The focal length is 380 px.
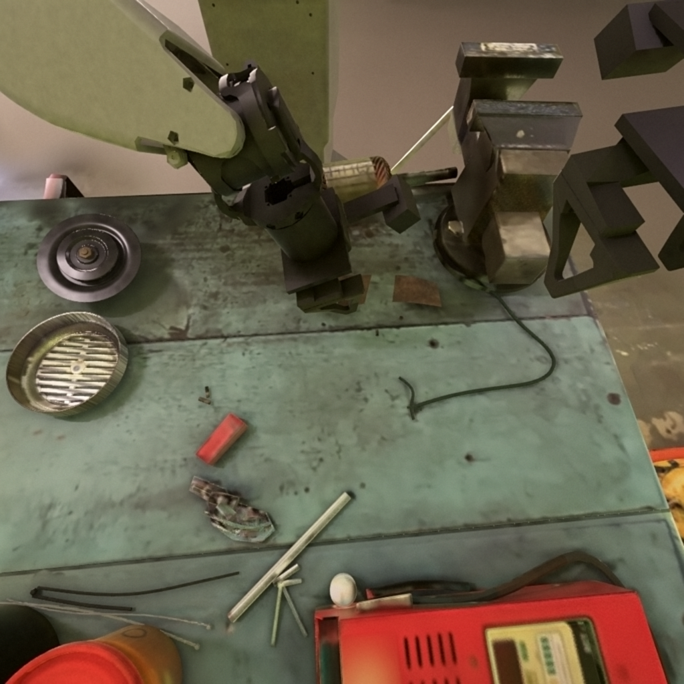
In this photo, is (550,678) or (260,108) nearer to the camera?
(260,108)

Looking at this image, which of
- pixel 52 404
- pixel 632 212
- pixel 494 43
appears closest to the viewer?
pixel 632 212

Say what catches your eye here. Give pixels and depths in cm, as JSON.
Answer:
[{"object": "dark cord", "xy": [532, 334], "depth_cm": 46.1}, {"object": "brown abrasive strip", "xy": [406, 287], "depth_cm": 48.5}, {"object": "dark stepped disc", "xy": [87, 267], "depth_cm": 43.2}, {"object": "mottled elongated scrap", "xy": [227, 515], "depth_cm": 35.3}, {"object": "round metal grille", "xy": [23, 372], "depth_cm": 41.6}]

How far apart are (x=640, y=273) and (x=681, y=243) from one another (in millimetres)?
122

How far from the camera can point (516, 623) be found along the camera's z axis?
29.8 cm

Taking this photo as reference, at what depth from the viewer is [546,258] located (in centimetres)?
42.0

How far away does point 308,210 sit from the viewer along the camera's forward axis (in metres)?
0.31

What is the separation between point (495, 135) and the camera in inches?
16.09

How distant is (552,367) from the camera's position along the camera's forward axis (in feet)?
1.46

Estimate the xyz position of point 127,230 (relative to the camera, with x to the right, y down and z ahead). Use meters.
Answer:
(-0.258, -0.133, 0.454)

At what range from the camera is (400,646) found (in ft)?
0.95

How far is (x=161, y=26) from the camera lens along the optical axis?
0.21 metres

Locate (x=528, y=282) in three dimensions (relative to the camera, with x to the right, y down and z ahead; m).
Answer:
(0.227, -0.073, 0.461)

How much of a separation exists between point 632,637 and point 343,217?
1.440ft

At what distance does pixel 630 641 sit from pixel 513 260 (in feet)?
1.15

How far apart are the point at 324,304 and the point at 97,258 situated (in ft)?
0.91

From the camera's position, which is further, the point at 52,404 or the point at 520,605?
the point at 52,404

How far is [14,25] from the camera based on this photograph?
214 mm
